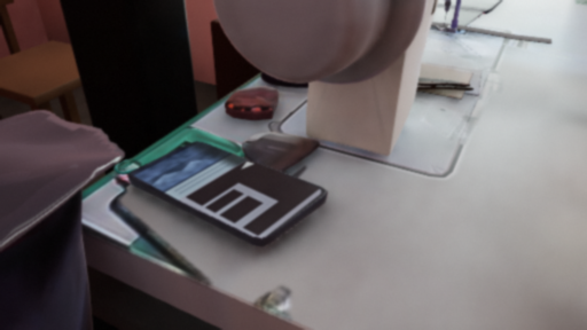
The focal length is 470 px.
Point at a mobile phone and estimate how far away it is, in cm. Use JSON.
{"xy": [190, 169], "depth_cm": 40.3}
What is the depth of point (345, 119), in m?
0.451
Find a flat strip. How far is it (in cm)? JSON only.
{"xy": [533, 39], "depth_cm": 73.2}
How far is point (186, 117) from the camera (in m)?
0.980
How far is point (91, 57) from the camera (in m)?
0.875
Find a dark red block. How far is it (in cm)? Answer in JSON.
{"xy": [242, 108], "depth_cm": 50.4}
